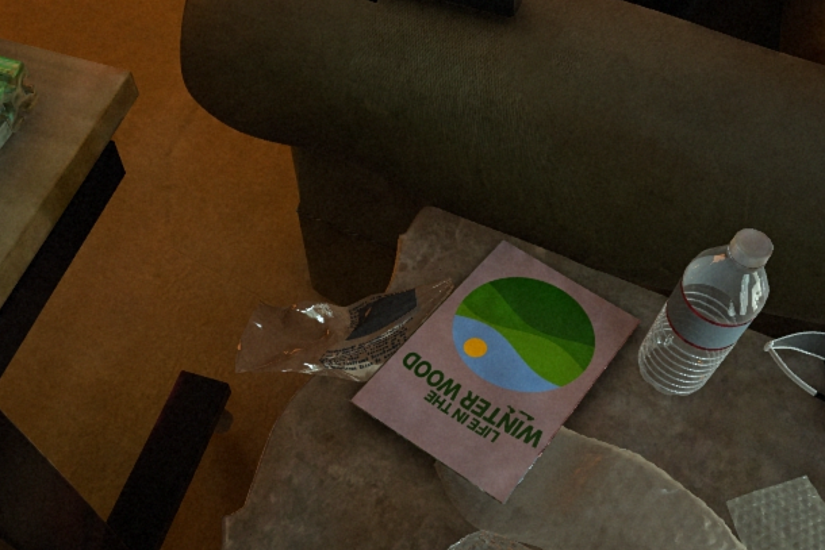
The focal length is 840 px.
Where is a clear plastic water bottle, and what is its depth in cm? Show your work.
Pixel: (701, 312)
Endpoints: (666, 301), (734, 344)
Size in pixels = sqrt((734 - 666)**2 + (344 - 301)**2) = 80 px
True size ~ 6.2 cm
Distance from the camera = focal length * true size / size in pixels = 840 * 6.2 / 80 = 65.1 cm
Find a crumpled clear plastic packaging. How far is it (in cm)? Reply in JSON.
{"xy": [284, 329], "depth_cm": 72.8}
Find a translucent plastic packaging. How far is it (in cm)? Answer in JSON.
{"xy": [568, 516], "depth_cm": 63.7}
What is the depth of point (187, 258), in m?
1.427
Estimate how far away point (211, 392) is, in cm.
117.0
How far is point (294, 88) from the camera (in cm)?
79.7
